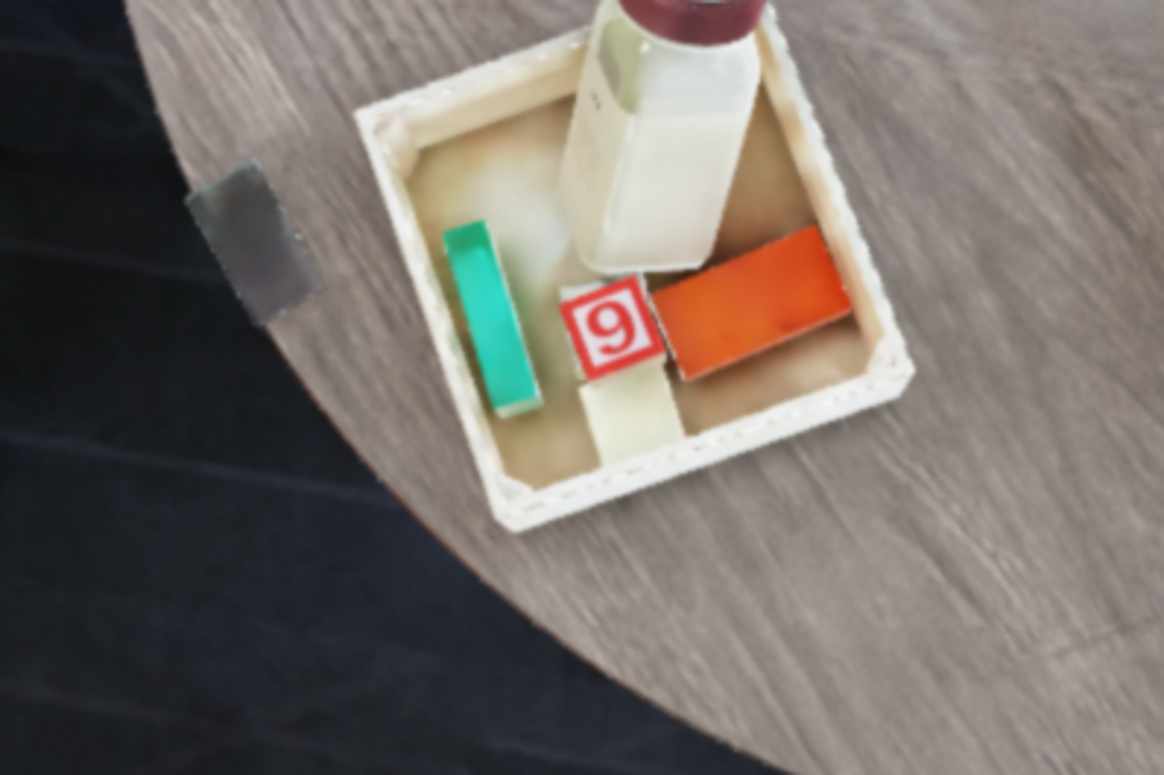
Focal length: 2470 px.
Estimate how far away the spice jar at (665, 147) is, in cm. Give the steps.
Real size ~ 5.4 cm
Opposite edges: (570, 122), (734, 166)
Apparent size = sqrt((734 - 570)**2 + (166 - 122)**2) = 170 px
Depth = focal length * real size / apparent size = 2470 * 5.4 / 170 = 78.5 cm
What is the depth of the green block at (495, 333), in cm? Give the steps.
Real size ~ 6.1 cm
Opposite edges: (463, 225), (519, 412)
Apparent size = sqrt((519 - 463)**2 + (412 - 225)**2) = 195 px
Depth = focal length * real size / apparent size = 2470 * 6.1 / 195 = 77.3 cm
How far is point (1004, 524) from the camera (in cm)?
76.9
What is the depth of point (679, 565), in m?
0.777
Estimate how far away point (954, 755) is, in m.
0.756
